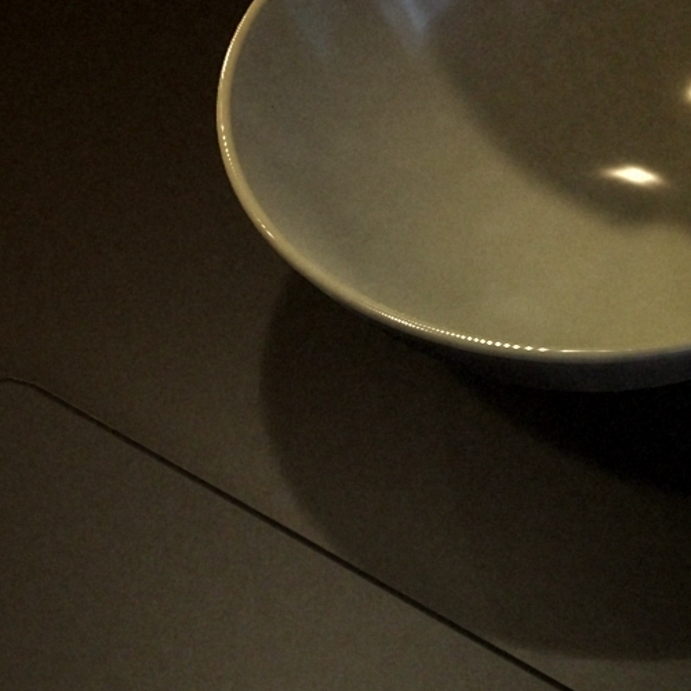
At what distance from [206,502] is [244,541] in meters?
0.01

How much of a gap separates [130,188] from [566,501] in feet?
0.48

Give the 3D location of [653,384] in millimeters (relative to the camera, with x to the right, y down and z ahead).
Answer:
(64, 8, 590)

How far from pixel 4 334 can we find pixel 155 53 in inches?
3.99

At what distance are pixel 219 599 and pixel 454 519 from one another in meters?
0.07

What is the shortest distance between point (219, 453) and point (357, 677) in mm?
91

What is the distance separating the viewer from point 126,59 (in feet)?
2.39

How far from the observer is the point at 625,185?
2.203ft

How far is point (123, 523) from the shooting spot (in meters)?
0.59

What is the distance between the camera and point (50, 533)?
59.2 cm

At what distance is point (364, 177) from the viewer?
0.66 metres

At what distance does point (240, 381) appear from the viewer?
0.65 metres

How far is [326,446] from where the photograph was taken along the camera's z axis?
634 millimetres

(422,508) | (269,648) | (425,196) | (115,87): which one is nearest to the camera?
(269,648)

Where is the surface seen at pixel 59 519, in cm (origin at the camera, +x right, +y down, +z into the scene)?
(-5.9, 3.6, 59.4)

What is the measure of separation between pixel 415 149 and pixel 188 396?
8.0 centimetres

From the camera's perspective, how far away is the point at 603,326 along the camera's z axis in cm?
64.1

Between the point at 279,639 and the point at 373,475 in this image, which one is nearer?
the point at 279,639

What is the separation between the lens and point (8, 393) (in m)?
0.62

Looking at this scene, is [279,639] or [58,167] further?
[58,167]

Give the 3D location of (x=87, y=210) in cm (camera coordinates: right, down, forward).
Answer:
(-6.3, -3.3, 69.2)

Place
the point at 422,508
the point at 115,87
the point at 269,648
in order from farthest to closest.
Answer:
the point at 115,87
the point at 422,508
the point at 269,648

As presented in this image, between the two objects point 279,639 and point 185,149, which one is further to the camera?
point 185,149
